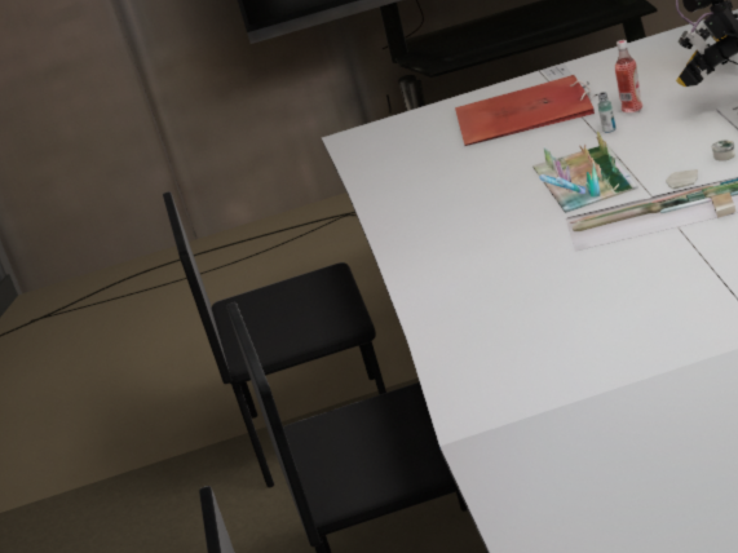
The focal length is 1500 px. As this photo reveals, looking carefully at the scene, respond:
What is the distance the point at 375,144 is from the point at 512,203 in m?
0.71

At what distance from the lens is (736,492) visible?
282.6 centimetres

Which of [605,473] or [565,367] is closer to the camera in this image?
[605,473]

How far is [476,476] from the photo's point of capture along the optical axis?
3068 millimetres

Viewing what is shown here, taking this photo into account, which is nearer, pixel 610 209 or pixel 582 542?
pixel 582 542

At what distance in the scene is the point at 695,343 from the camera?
328.3 centimetres

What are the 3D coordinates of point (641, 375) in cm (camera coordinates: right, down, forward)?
(58.7, 21.3, 322.9)

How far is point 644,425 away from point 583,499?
0.25m

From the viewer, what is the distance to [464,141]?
4471 millimetres

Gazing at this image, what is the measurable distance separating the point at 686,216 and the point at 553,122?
30.67 inches

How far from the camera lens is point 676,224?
3.75 m

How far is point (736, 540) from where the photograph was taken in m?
2.71

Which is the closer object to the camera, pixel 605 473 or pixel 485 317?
pixel 605 473

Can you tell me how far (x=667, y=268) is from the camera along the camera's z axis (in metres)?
3.58

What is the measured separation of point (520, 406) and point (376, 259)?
34.18 inches

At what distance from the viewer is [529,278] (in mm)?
3701

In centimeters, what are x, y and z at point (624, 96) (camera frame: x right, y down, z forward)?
(74.5, -52.5, 434.8)
